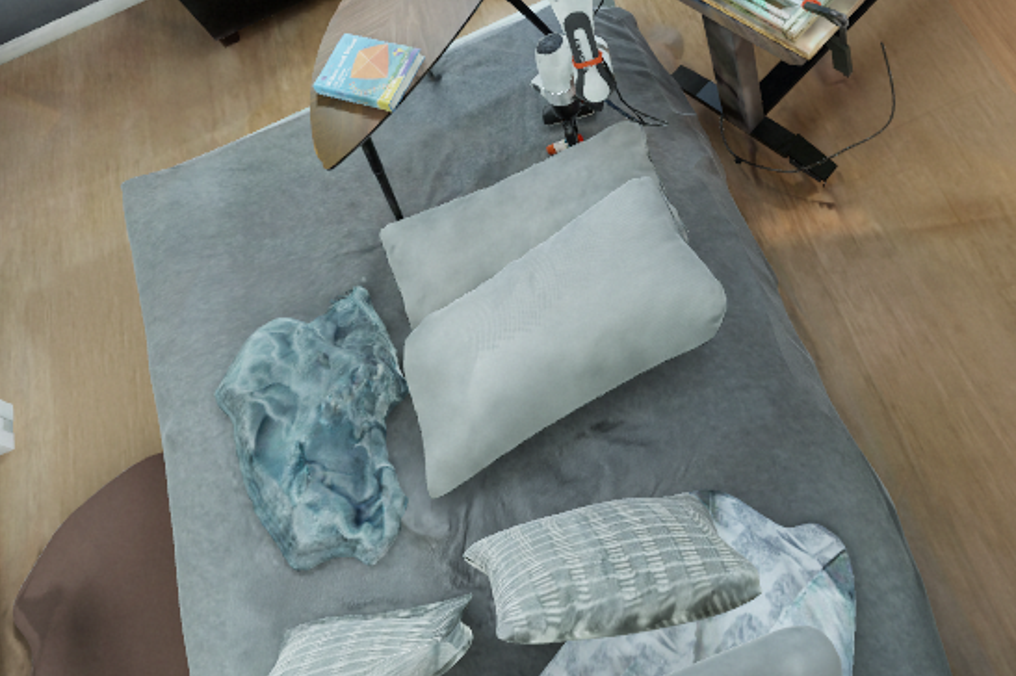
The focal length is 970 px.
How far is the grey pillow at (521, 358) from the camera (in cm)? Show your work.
True size ≈ 75.4 cm
Endpoints: (420, 425), (690, 247)
Size in the image = √((690 - 420)² + (425 - 247)²) = 323 px
Depth = focal length × true size / size in the image = 970 × 75.4 / 323 = 226.4 cm
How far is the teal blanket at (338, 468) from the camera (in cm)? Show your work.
True size ≈ 68.8 cm
Endpoints: (282, 317), (374, 564)
Size in the image = √((374 - 282)² + (564 - 317)²) = 264 px
Depth = focal length × true size / size in the image = 970 × 68.8 / 264 = 252.8 cm
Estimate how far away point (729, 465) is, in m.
2.175
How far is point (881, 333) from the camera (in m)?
2.731
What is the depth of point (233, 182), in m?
2.926
